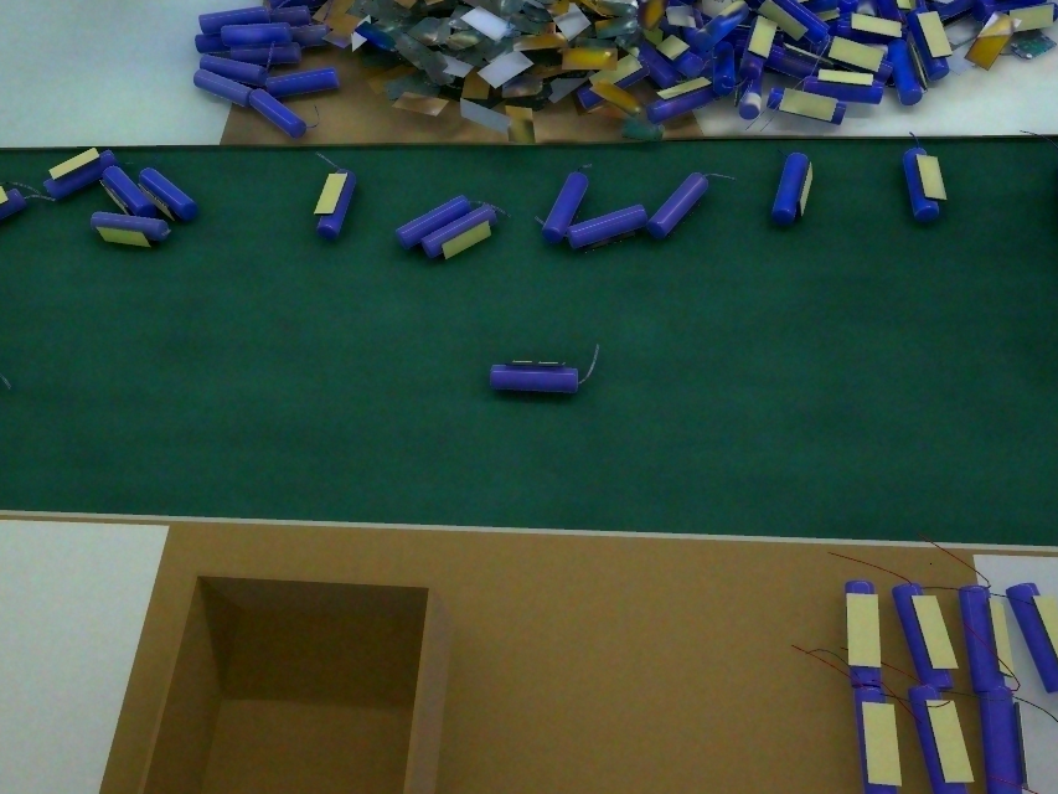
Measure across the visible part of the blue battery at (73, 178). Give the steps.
Actual size ≈ 6.6 cm
Opposite edges: (48, 192), (115, 158)
Apparent size = √((115 − 48)² + (192 − 158)²) = 75 px
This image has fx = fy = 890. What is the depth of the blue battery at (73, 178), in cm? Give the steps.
Distance from the camera = focal length × actual size ÷ apparent size = 890 × 6.6 ÷ 75 = 78.3 cm
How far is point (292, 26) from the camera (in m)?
0.898
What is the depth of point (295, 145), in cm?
82.8
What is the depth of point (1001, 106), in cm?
77.9
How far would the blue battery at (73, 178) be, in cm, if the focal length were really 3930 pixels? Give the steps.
Distance from the camera = focal length × actual size ÷ apparent size = 3930 × 6.6 ÷ 75 = 345.8 cm
